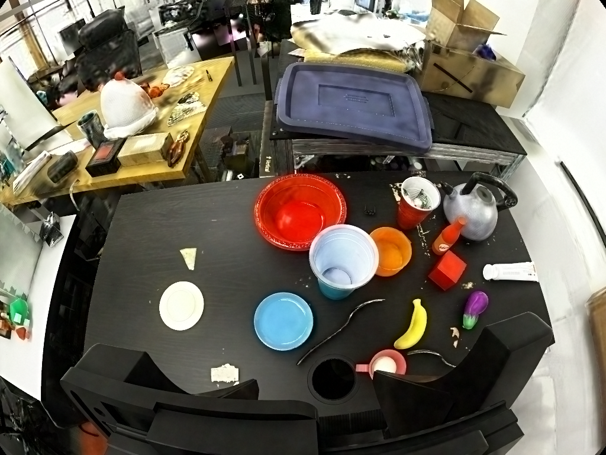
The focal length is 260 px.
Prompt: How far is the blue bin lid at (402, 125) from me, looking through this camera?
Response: Approximately 53.6 cm.

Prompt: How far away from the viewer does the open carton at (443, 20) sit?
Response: Approximately 52.6 cm.

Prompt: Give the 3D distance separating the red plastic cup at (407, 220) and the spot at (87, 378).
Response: Approximately 50.3 cm.

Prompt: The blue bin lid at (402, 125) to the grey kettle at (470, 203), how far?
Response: Approximately 23.5 cm.

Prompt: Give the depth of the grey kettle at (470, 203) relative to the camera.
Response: Approximately 44.5 cm.

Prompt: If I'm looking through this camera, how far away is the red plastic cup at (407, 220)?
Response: Approximately 47.0 cm.

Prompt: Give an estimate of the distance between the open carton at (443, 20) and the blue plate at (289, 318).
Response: Approximately 91.7 cm.

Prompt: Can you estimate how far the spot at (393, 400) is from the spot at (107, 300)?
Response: Approximately 58.0 cm.

